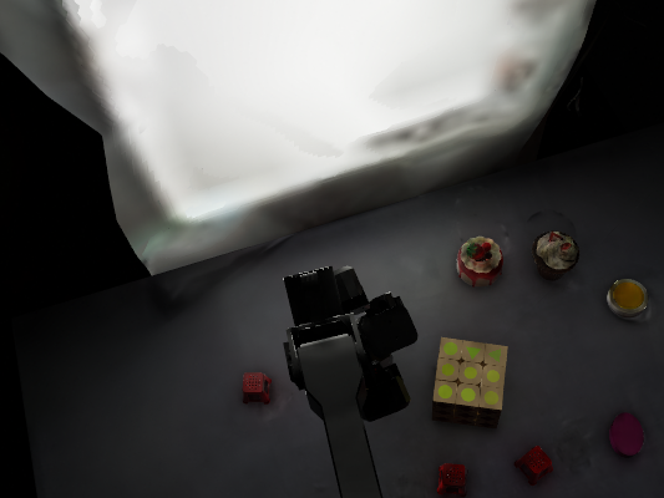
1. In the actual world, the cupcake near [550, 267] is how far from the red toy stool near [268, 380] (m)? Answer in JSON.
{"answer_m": 0.43}
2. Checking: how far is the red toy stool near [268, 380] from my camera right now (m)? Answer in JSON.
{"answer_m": 1.27}
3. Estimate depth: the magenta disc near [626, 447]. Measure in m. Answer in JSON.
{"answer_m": 1.19}
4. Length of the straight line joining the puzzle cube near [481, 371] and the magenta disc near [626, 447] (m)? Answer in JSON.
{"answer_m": 0.22}
